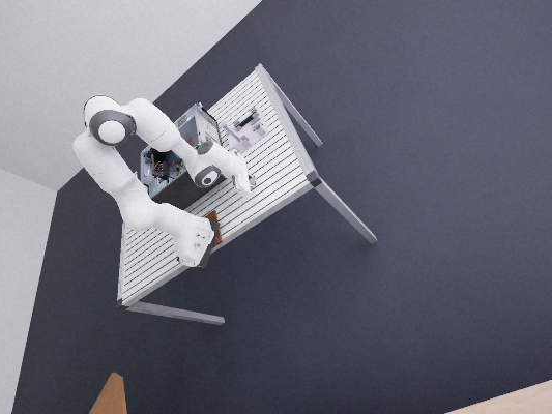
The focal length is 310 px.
> Which one is closer to the lens, the pinkish-purple parts holder located at 242,144 or the point at 279,244, in this image?
[A] the point at 279,244 [B] the pinkish-purple parts holder located at 242,144
B
> distance from camera to the point at 220,157?
[A] 1.16 metres [B] 2.46 metres [C] 1.69 metres [D] 0.80 metres
A
> How far into the scene is the point at 551,300, counting from the camera?
[A] 1.90 metres [B] 1.28 metres
B
> From the pinkish-purple parts holder located at 242,144, how far is the point at 164,341?
[A] 4.21 metres [B] 1.77 metres [C] 2.73 metres [D] 1.14 metres
B
